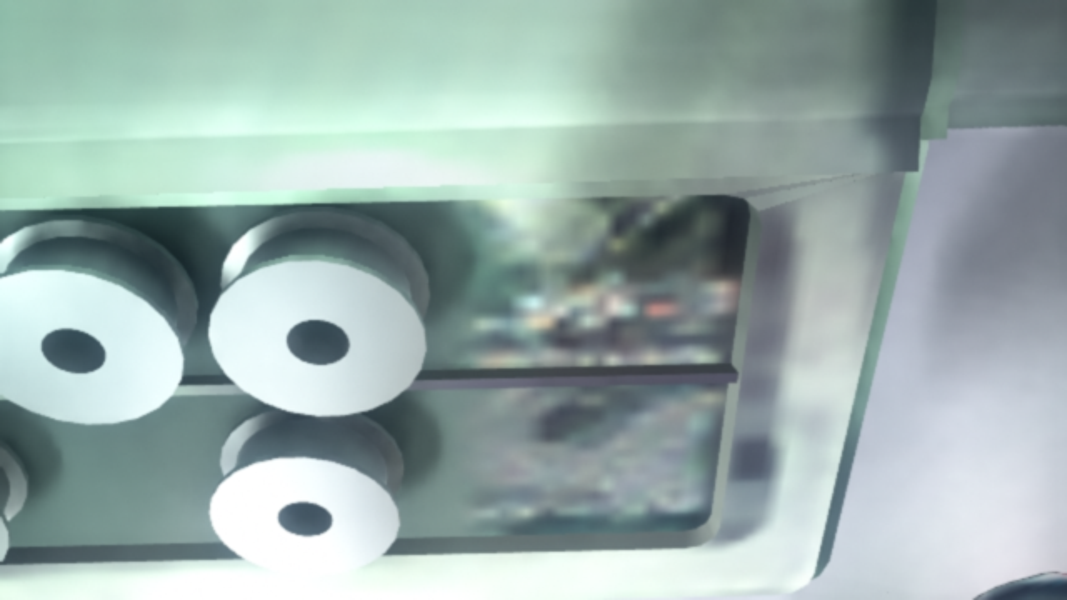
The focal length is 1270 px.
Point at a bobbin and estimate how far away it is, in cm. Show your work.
Location: (265, 509)
Endpoints: (218, 483), (396, 500)
Apparent size = √((396 - 218)² + (500 - 483)²) = 179 px
True size ≈ 1.9 cm
Distance = focal length · true size / apparent size = 1270 · 1.9 / 179 = 13.5 cm
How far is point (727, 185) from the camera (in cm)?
11.8
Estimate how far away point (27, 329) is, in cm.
11.9
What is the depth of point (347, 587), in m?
0.16
